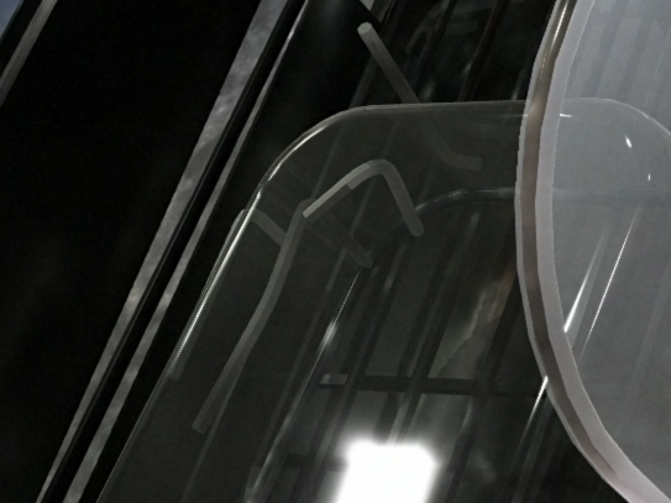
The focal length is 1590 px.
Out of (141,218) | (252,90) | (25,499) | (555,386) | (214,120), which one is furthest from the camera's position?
(214,120)

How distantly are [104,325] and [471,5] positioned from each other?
193 mm

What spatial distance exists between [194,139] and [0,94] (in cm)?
8.2

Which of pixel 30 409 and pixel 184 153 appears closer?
pixel 30 409

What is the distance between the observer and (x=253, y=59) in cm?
67.1

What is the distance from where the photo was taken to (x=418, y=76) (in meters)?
0.52

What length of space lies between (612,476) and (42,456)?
0.26 meters

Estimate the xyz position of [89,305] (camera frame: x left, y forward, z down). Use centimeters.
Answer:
(7.6, 49.4, 1.7)

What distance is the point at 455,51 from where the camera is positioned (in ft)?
1.91

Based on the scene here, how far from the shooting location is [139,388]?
0.50m

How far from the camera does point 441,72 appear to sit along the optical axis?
0.58m

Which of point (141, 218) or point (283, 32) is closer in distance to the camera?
point (141, 218)

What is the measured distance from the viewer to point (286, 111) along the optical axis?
547 mm

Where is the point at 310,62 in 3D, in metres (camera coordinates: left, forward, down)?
(0.009, 0.557, -0.066)

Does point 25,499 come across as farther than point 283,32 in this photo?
No

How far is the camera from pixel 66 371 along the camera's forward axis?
487mm

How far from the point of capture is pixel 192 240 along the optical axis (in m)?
0.62

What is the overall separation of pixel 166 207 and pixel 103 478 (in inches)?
3.59

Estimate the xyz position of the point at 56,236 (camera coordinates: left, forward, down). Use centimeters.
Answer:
(8.5, 48.3, -0.4)

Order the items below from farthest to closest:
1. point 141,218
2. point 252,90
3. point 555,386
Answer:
1. point 252,90
2. point 141,218
3. point 555,386

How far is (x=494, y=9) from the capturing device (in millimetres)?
517

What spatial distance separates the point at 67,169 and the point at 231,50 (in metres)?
0.08
